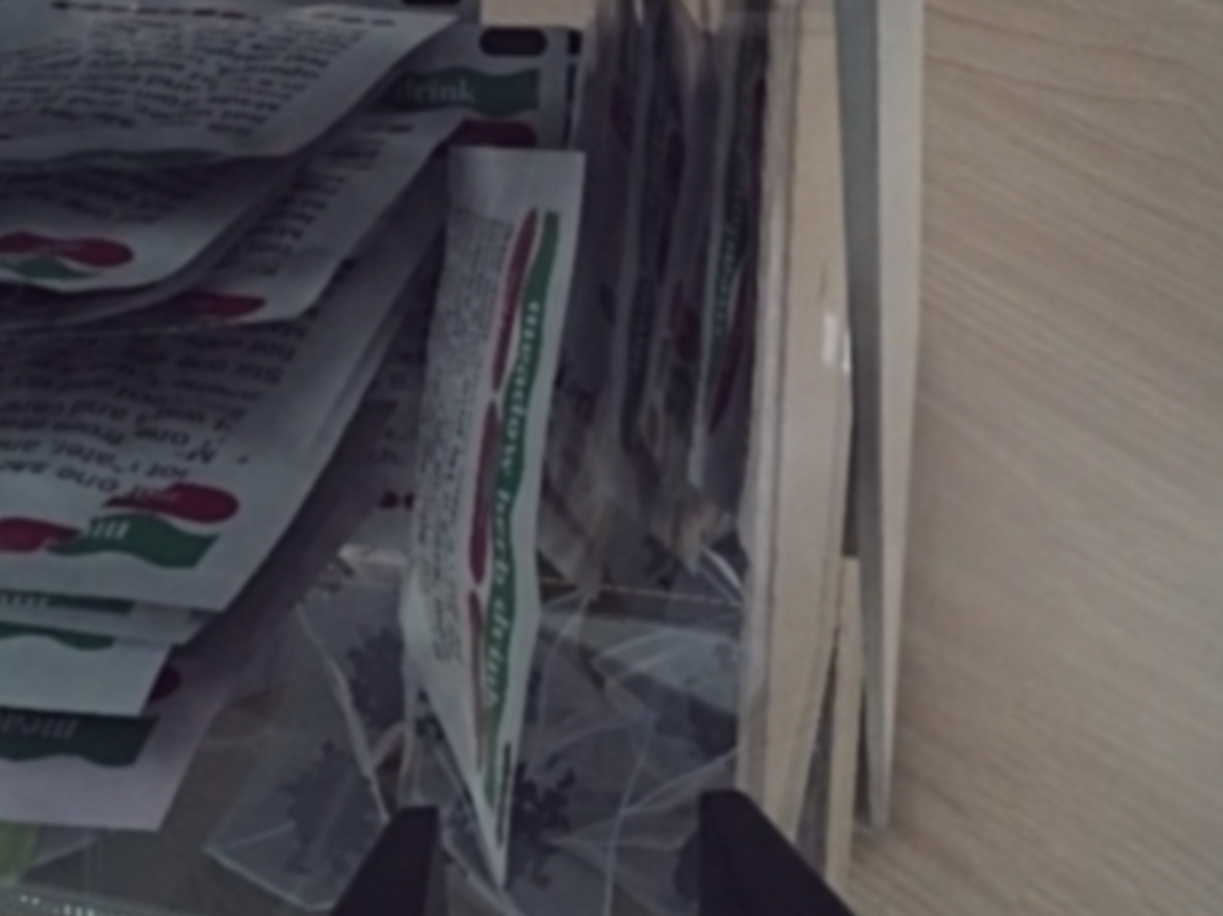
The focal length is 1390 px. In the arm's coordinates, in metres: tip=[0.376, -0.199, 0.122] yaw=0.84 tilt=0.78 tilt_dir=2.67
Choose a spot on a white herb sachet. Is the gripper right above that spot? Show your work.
White herb sachet: at (193, 525)
Where the gripper would land: (671, 845)
Error right in the picture ≈ -0.045 m
Error up in the picture ≈ 0.034 m
Picture right, in the arm's axes = (cos(yaw), sin(yaw)) = (cos(0.84), sin(0.84)) = (0.667, 0.745)
Picture up, in the arm's axes = (-sin(yaw), cos(yaw)) = (-0.745, 0.667)
Move = error right × picture right + error up × picture up = -0.045 × (0.667, 0.745) + 0.034 × (-0.745, 0.667) = (-0.055, -0.011) m
Goal = tip + move = (0.376, -0.199) + (-0.055, -0.011) = (0.321, -0.210) m
Distance to move = √((-0.055)² + (-0.011)²) = 0.056 m
Lined up (within 0.02 m)? 0.056 ≥ 0.02, so no
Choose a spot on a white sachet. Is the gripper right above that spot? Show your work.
White sachet: at (17, 612)
Where the gripper would land: (671, 845)
Error right in the picture ≈ -0.060 m
Error up in the picture ≈ 0.025 m
Picture right, in the arm's axes = (cos(yaw), sin(yaw)) = (cos(0.84), sin(0.84)) = (0.667, 0.745)
Picture up, in the arm's axes = (-sin(yaw), cos(yaw)) = (-0.745, 0.667)
Move = error right × picture right + error up × picture up = -0.060 × (0.667, 0.745) + 0.025 × (-0.745, 0.667) = (-0.059, -0.028) m
Goal = tip + move = (0.376, -0.199) + (-0.059, -0.028) = (0.317, -0.227) m
Distance to move = √((-0.059)² + (-0.028)²) = 0.065 m
Lined up (within 0.02 m)? 0.065 ≥ 0.02, so no
